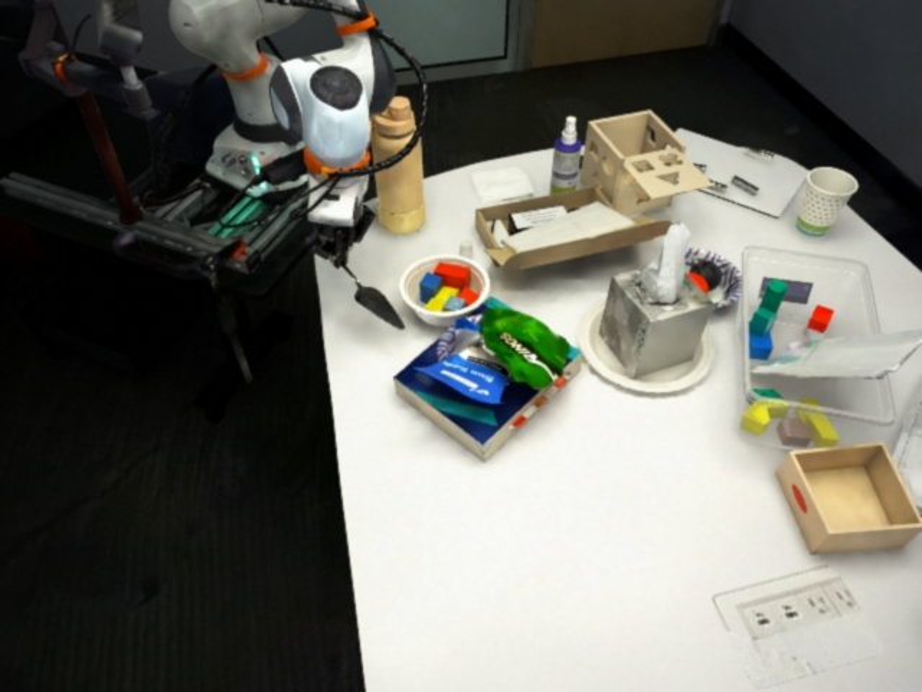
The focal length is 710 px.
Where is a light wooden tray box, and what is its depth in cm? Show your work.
Pixel: (857, 490)
Edges: (843, 445), (854, 552)
Span in the image = √((854 − 843)² + (552 − 445)²) = 108 px
Real span ≈ 14.3 cm
Depth = focal length × real span / span in the image = 710 × 14.3 / 108 = 94.0 cm
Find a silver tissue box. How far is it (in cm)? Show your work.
Pixel: (641, 345)
Edges: (603, 311), (701, 335)
Span in the image = √((701 − 603)² + (335 − 311)²) = 101 px
Real span ≈ 15.7 cm
Depth = focal length × real span / span in the image = 710 × 15.7 / 101 = 110.4 cm
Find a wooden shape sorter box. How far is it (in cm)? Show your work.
Pixel: (630, 179)
Edges: (580, 174), (684, 151)
Span in the image = √((684 − 580)² + (174 − 151)²) = 107 px
Real span ≈ 21.8 cm
Depth = focal length × real span / span in the image = 710 × 21.8 / 107 = 144.7 cm
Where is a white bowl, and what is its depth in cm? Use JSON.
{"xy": [409, 291], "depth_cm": 123.6}
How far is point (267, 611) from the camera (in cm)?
167.6
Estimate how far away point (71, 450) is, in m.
1.985
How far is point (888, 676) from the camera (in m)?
0.840
